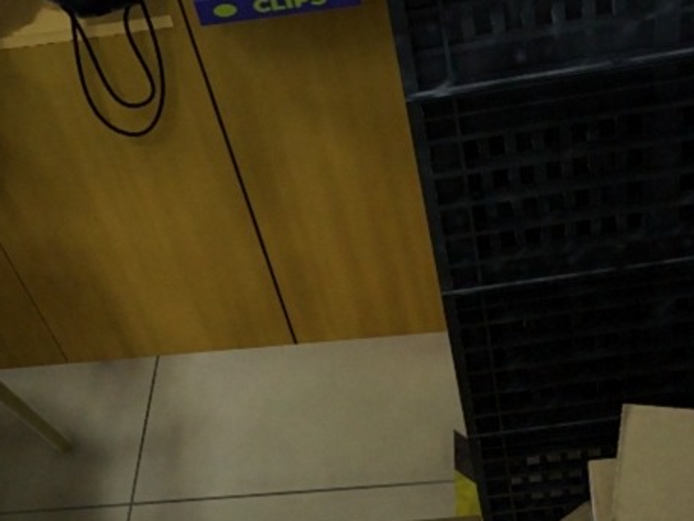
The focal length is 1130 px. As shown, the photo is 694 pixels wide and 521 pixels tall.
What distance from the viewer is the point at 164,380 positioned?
80.28 inches

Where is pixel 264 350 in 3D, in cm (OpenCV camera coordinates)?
(-14.8, 16.3, 204.5)

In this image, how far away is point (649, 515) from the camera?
0.664m

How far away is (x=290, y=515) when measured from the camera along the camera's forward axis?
5.901ft

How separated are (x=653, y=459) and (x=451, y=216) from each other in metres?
0.579

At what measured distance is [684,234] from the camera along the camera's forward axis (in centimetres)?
125.1

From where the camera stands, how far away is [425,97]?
43.75 inches

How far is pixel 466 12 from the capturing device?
1.054 m

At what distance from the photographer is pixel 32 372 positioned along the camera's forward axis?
2.112 metres

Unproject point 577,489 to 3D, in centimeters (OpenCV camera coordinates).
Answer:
(35.6, 35.4, 173.5)

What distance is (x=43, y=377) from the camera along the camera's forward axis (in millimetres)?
2099
